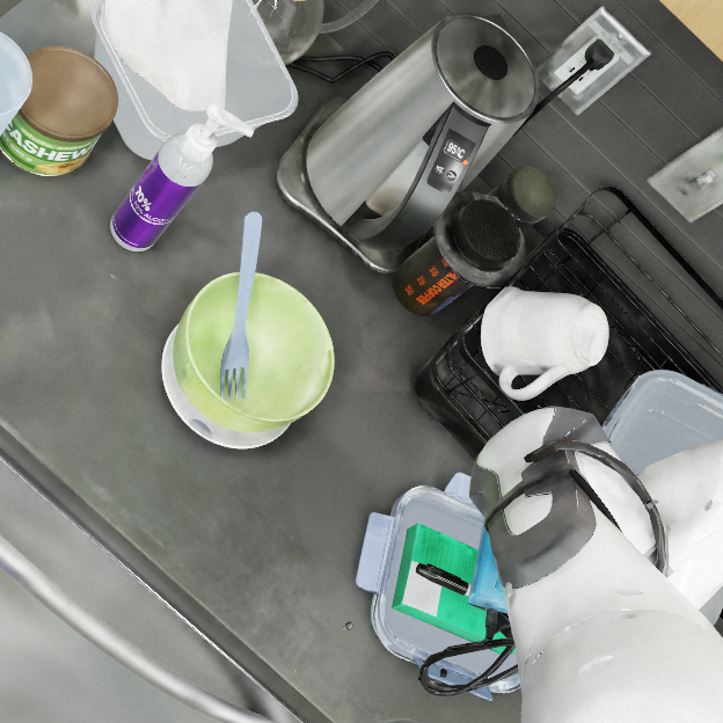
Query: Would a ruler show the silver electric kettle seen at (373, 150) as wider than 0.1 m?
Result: yes
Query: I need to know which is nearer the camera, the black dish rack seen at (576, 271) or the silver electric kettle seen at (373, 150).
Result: the silver electric kettle
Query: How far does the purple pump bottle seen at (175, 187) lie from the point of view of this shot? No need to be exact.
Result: 1.1 m
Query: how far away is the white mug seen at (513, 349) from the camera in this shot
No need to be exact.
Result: 1.2 m
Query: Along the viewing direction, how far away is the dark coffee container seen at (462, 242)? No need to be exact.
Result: 1.2 m
